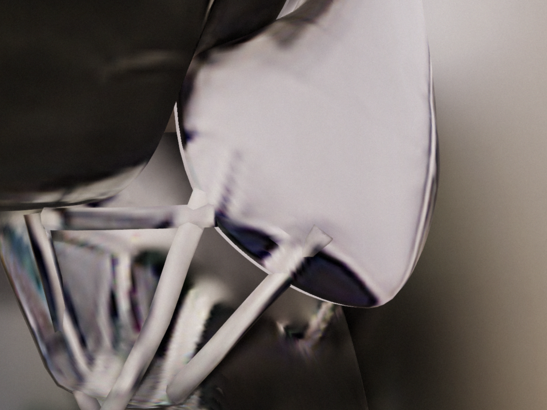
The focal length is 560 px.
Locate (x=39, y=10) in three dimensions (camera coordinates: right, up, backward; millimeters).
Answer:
(-105, 87, -247)

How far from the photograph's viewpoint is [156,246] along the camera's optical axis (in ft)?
1.19

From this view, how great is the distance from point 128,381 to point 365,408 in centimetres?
17.6

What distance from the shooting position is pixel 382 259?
0.31 meters

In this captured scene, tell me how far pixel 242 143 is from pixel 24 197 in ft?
0.40

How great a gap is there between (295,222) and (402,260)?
0.07 metres

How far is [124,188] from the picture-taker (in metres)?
0.32

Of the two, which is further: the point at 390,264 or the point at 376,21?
the point at 376,21

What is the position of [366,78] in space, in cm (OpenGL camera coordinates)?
(5.5, 7.4, -32.8)

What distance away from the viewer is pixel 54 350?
0.33 m

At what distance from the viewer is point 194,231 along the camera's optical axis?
0.970 feet

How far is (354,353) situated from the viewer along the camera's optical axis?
0.41 m

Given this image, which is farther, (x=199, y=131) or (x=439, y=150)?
(x=439, y=150)

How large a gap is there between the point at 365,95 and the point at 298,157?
61mm

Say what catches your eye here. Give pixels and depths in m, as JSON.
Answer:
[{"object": "pale rounded panel", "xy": [327, 214], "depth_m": 0.298}]

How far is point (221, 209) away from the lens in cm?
29.3

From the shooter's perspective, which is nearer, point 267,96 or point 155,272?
point 267,96

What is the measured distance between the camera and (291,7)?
37.7 cm
